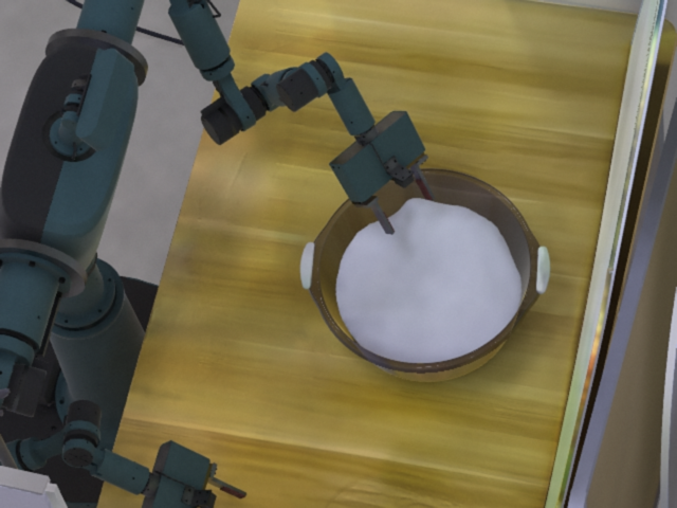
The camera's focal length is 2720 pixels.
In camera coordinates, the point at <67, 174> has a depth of 4.18 metres.
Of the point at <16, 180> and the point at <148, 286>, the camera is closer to the point at <16, 180>.
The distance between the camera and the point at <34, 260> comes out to 4.15 metres.
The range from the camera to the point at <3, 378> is 4.09 metres.
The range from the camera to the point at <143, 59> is 4.35 metres.
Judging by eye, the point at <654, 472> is 4.92 metres from the camera.
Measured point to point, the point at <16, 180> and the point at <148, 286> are 1.08 metres apart.
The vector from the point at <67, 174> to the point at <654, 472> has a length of 1.34 metres.
